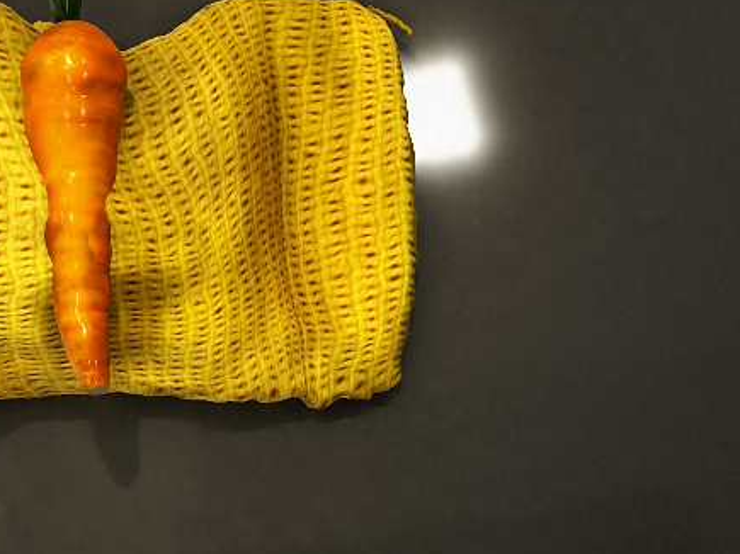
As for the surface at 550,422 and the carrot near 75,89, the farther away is the surface at 550,422.
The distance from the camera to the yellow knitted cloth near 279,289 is 583 mm.
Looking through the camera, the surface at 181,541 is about 585 mm away.
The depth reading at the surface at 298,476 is 600 mm.
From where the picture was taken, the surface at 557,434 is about 625 mm away.
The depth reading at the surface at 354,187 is 613 mm.
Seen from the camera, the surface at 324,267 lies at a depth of 600 mm.
